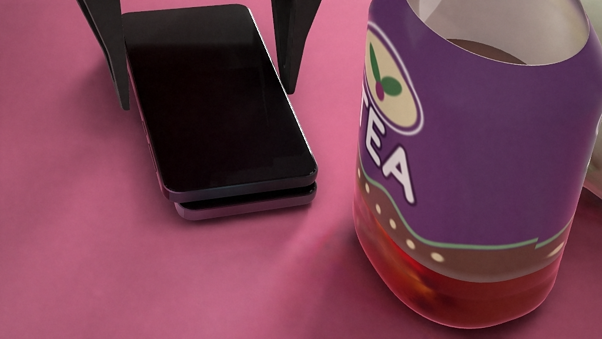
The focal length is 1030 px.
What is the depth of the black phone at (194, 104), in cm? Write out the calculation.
Physical span ≈ 8.3 cm
Edges: (141, 119), (281, 81)
Apparent span = √((281 − 141)² + (119 − 81)²) = 145 px
Depth = focal length × physical span / apparent span = 1030 × 8.3 / 145 = 59.0 cm
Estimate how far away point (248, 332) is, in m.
0.470
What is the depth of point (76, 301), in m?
0.472
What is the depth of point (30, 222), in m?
0.505
